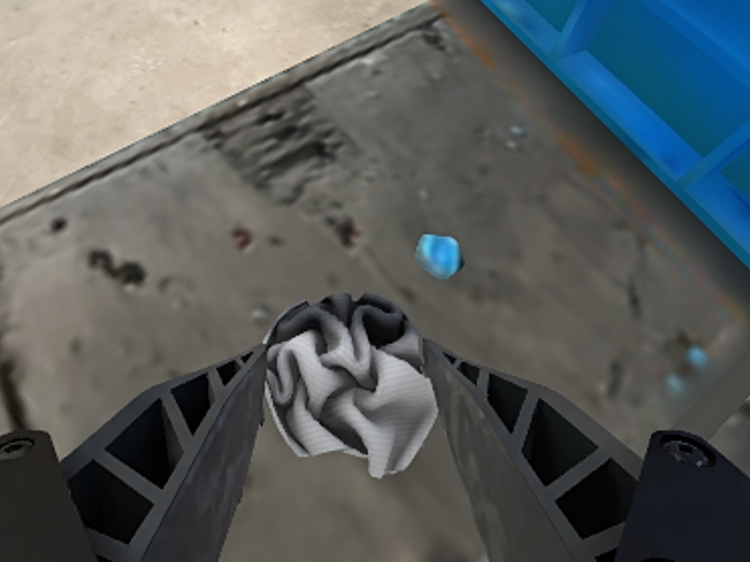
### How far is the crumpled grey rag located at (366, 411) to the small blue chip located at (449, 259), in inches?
About 2.6 in.

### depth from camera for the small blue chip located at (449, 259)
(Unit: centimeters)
About 15.6 cm.

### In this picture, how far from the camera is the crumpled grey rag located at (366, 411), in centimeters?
About 10.9 cm.

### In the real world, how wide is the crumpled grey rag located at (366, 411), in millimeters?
About 43 mm.

